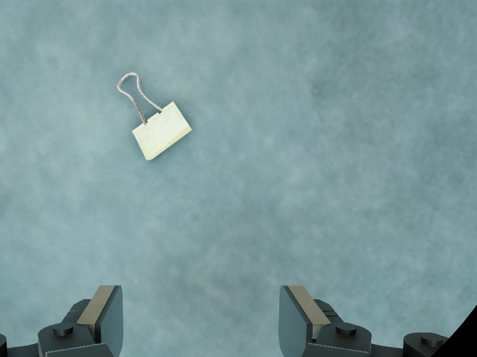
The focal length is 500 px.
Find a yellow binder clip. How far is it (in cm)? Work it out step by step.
Position in the image: (154, 133)
Endpoints: (124, 76), (169, 145)
Apparent span = √((169 - 124)² + (145 - 76)²) = 82 px
Real span ≈ 5.3 cm
Depth = focal length × real span / apparent span = 500 × 5.3 / 82 = 32.3 cm
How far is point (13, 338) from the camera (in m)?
0.353
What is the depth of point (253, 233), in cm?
34.0
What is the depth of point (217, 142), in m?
0.329
